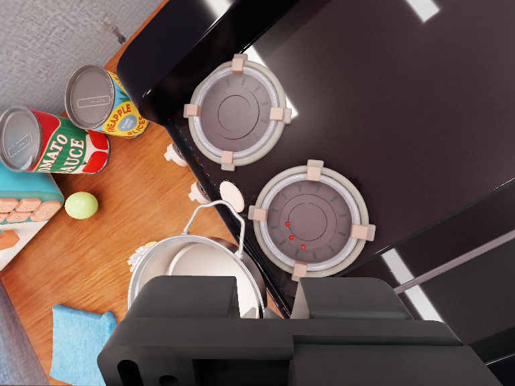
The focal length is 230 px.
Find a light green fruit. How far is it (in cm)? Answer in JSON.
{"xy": [88, 202], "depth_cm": 29.1}
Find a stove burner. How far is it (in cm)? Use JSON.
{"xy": [235, 126], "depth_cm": 19.7}
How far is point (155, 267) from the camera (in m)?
0.175
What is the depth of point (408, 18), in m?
0.161
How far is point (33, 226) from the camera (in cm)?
31.8
